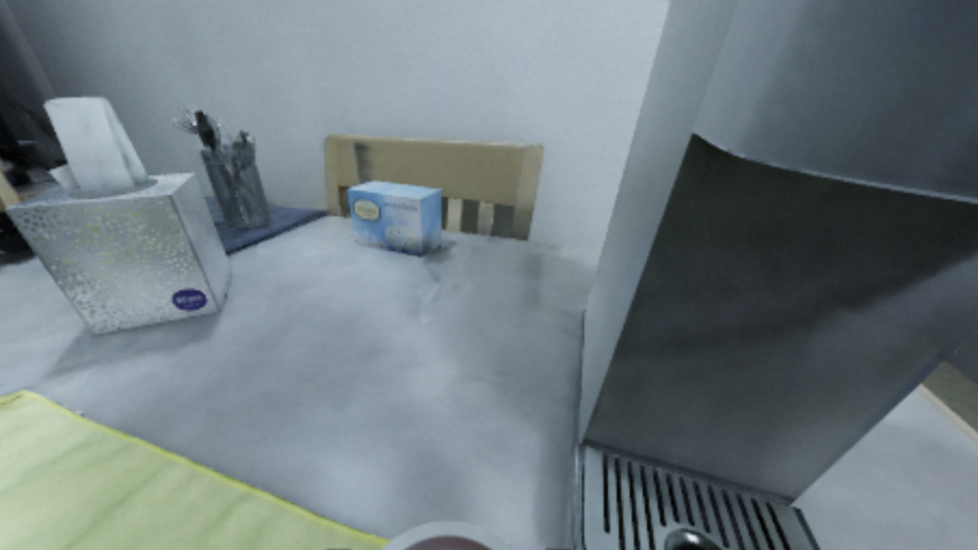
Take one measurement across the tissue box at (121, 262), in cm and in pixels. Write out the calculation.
Physical span ≈ 13.3 cm
Edges: (109, 195), (134, 326)
Span in the image = sqrt((134 - 109)^2 + (326 - 195)^2) = 133 px
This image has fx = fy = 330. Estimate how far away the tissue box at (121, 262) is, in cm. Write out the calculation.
Depth = focal length * physical span / span in the image = 330 * 13.3 / 133 = 33.0 cm
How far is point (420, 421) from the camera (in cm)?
24.7
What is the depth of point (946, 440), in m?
0.233
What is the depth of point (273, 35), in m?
0.656
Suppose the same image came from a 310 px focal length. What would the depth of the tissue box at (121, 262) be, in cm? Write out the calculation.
Depth = focal length * physical span / span in the image = 310 * 13.3 / 133 = 31.0 cm
